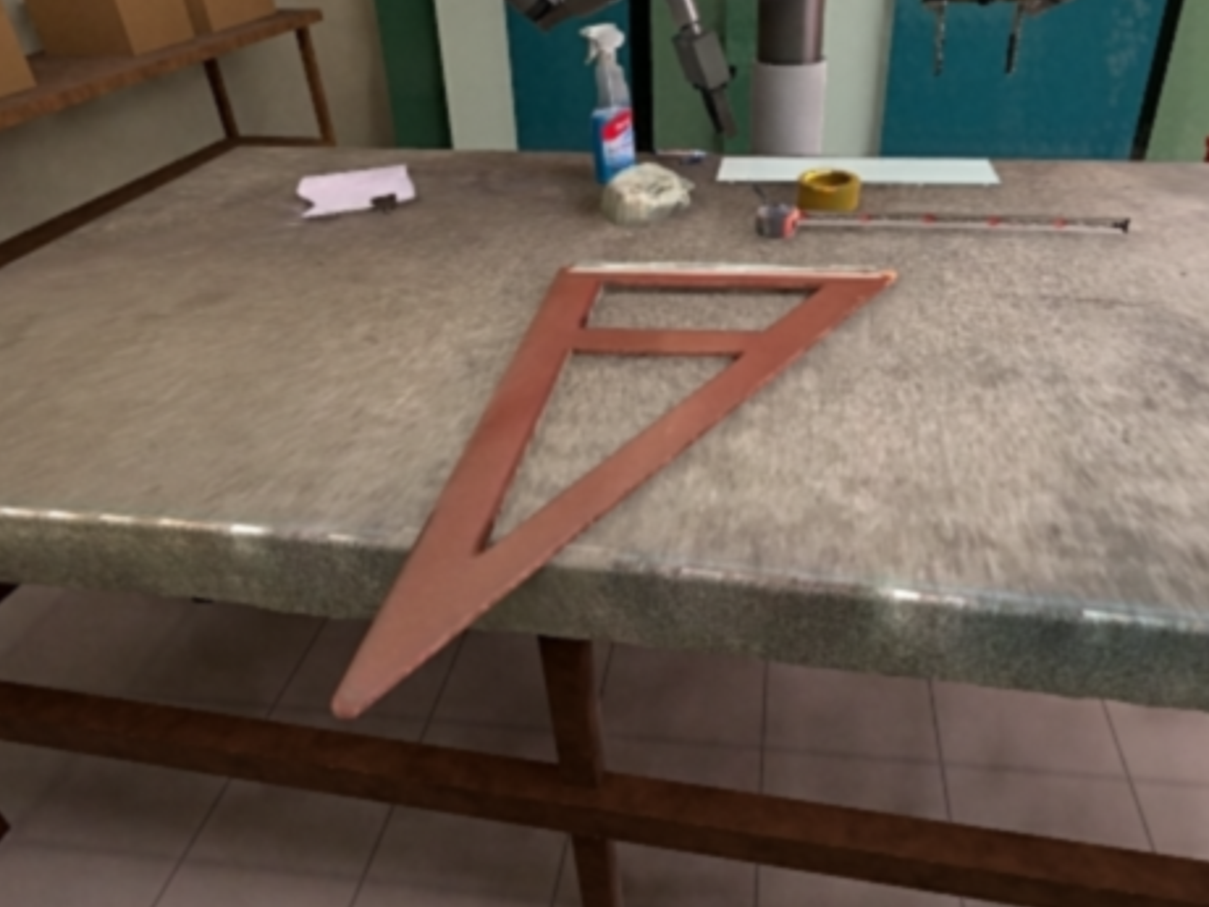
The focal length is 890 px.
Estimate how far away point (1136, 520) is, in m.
0.821
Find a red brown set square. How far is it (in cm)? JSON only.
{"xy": [481, 483], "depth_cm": 88.6}
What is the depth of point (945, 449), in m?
0.924
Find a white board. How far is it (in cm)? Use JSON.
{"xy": [908, 169], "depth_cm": 165.8}
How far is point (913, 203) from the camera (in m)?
1.524
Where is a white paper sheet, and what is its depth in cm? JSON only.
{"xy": [334, 200], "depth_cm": 161.5}
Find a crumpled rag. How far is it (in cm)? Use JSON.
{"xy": [656, 192], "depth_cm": 152.5}
